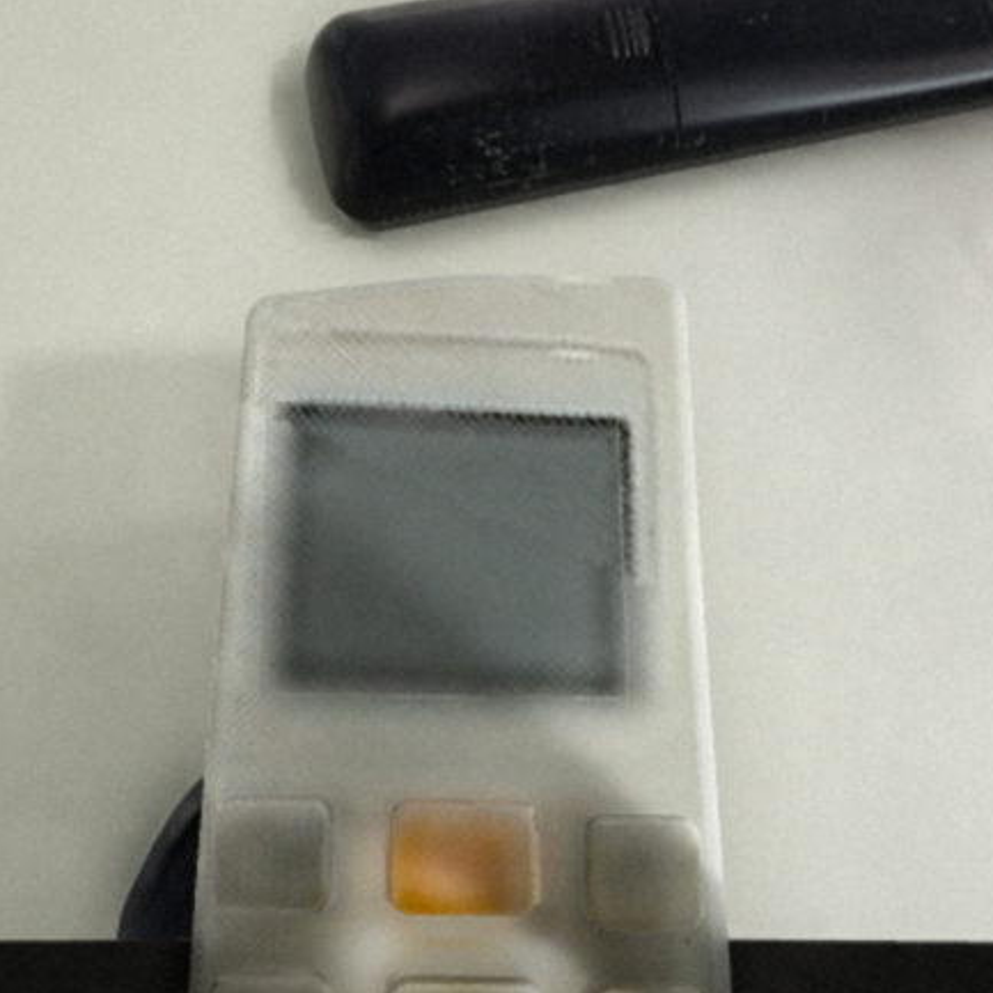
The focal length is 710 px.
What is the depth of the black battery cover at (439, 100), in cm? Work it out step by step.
Physical span: about 6.2 cm
Edge pixels: (311, 126), (667, 55)
Apparent span = sqrt((667 - 311)^2 + (126 - 55)^2) = 363 px
Distance from the camera = focal length * physical span / apparent span = 710 * 6.2 / 363 = 12.1 cm
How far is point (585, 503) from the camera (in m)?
0.061
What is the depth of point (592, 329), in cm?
6.4
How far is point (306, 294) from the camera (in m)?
0.064
